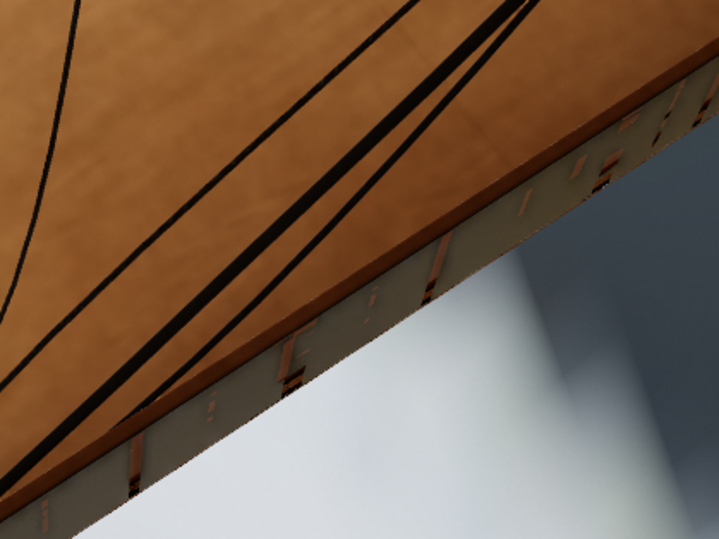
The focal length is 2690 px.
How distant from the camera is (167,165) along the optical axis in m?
1.966

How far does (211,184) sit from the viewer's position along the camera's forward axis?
1537 mm

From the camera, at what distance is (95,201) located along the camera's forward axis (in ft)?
6.397

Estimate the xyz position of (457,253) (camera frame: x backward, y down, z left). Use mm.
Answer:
(-1878, -11, -68)

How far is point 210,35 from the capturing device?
2010 mm

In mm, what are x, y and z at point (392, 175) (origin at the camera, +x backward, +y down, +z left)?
(-1980, -69, -24)

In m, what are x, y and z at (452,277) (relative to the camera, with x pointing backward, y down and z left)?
(-1.925, 0.005, -0.066)

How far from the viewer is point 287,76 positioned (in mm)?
2003

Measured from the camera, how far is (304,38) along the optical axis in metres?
2.016

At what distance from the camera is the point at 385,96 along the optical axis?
2.004 meters

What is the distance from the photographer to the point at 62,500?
175.8cm

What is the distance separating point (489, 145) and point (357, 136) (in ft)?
0.322

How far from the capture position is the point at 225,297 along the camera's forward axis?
6.337ft

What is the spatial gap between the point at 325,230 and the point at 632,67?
1.387 feet
